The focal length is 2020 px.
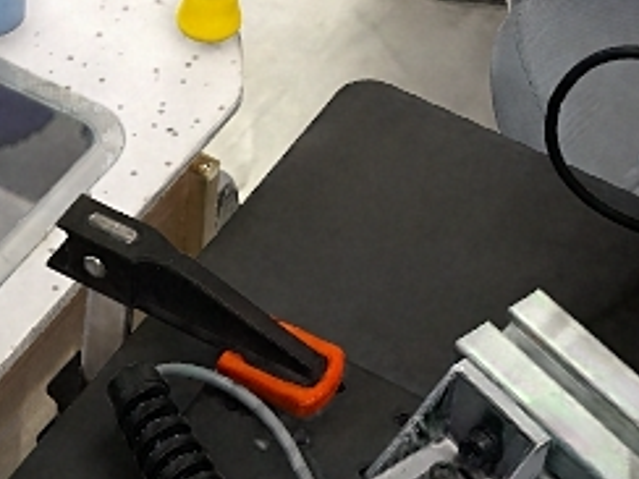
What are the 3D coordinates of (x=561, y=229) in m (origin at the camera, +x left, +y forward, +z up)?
(-0.089, 0.753, 0.004)

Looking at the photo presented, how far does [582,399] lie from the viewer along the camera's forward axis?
0.65m

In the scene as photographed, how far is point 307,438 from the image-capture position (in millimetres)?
664

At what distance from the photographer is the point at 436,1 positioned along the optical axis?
74.89 inches

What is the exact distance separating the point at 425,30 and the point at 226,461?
4.116ft

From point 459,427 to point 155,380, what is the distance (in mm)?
98

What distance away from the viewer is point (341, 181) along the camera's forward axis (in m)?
0.76

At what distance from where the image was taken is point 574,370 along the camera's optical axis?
643 millimetres

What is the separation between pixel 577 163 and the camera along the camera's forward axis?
1.13 metres

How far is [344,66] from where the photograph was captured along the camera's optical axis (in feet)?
6.01

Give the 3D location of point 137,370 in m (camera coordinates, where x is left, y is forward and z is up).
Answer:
(0.058, 0.643, -0.042)

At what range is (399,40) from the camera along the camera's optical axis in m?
1.86

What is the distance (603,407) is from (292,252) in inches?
5.54

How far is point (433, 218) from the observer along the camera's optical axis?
75.1 centimetres

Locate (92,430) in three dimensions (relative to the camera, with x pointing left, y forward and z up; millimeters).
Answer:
(75, 672, -64)

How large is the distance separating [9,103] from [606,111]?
356mm
